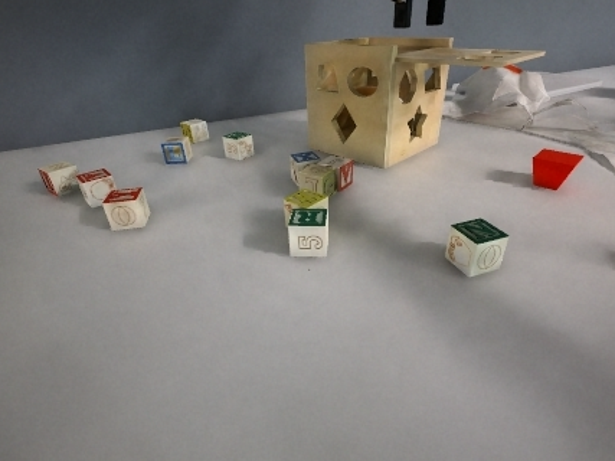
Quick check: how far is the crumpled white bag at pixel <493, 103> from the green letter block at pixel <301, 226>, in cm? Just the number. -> 51.3
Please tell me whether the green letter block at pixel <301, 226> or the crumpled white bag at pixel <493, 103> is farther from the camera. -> crumpled white bag
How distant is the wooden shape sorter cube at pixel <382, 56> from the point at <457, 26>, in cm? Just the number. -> 60.3
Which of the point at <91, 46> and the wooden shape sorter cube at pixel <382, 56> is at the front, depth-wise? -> wooden shape sorter cube at pixel <382, 56>
